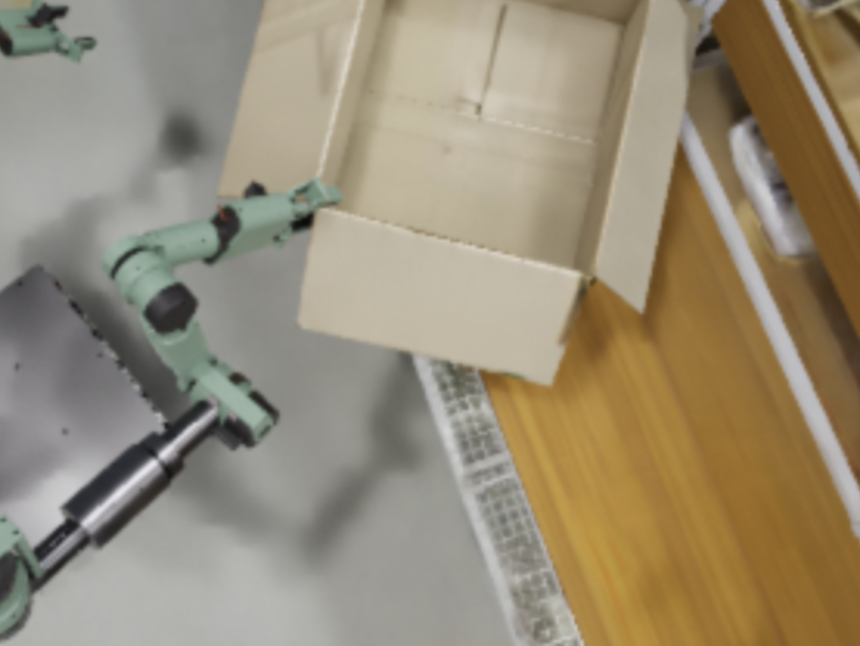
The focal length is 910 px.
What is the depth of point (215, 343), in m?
2.456
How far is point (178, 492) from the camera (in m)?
2.374
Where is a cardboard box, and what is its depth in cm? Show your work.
Position in the image: (516, 88)
Edge pixels: (239, 96), (667, 189)
Apparent size = sqrt((667 - 239)^2 + (189 - 96)^2) = 438 px
Actual size: about 63.7 cm
Depth = focal length * actual size / apparent size = 910 * 63.7 / 438 = 132.3 cm
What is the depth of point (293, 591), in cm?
233.1
